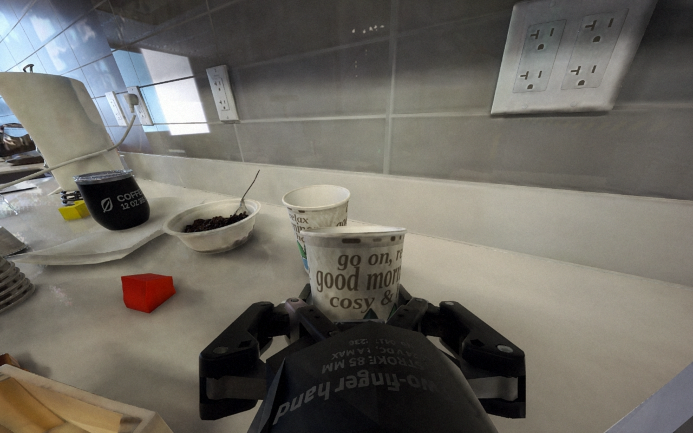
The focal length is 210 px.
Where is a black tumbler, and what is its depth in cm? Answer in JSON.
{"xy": [116, 214], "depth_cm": 42.3}
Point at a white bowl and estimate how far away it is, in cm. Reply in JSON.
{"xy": [240, 235], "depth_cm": 37.0}
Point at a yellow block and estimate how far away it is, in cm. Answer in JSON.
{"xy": [82, 212], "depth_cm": 53.3}
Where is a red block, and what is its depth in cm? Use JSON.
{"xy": [137, 299], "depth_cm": 25.4}
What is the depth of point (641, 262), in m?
0.278
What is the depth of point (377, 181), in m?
0.408
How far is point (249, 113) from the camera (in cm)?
50.2
